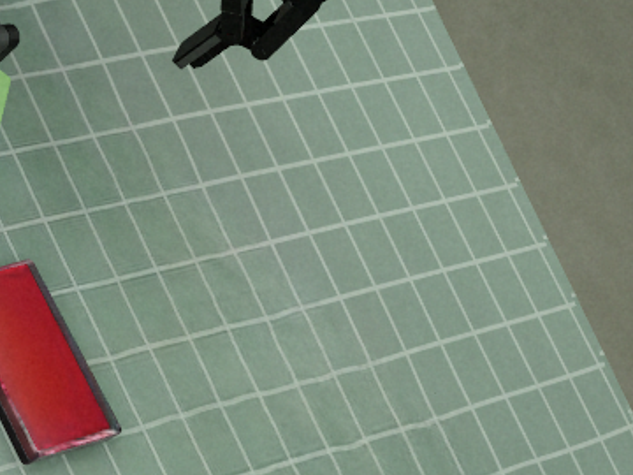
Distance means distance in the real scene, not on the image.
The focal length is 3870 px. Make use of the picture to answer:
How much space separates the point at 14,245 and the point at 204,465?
0.181 meters

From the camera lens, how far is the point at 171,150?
250.4 cm

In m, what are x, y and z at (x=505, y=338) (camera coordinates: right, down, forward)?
(0.131, 0.070, 2.675)

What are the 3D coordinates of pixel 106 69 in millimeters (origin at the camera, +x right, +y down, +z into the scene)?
(-135, -108, 2493)

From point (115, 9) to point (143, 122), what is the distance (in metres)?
0.084

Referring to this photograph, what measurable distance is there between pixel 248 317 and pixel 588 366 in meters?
0.345

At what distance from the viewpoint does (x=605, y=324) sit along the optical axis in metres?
4.124

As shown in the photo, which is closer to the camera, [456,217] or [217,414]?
[217,414]

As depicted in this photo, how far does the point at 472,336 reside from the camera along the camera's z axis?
2.648 meters

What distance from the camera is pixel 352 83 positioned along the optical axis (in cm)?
268.2

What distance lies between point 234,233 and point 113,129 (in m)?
0.109

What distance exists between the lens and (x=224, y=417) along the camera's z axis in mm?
2420

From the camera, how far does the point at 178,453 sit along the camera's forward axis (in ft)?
7.787

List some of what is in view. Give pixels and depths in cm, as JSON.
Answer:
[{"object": "red rectangular slab", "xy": [20, 451], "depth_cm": 226.7}]

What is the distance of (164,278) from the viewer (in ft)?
8.004

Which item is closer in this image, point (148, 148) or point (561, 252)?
point (148, 148)

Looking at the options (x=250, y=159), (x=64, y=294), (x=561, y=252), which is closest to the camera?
(x=64, y=294)

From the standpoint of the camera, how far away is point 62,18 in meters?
2.485
